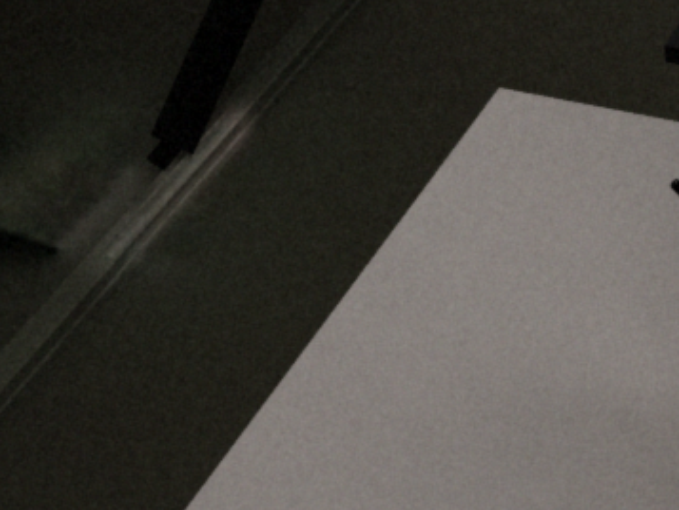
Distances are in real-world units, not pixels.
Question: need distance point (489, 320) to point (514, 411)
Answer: 6.8 centimeters.

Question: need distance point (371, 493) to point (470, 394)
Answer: 7.7 centimeters.

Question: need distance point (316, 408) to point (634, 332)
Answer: 16.6 centimeters.

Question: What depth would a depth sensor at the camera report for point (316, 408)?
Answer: 99.4 centimeters.

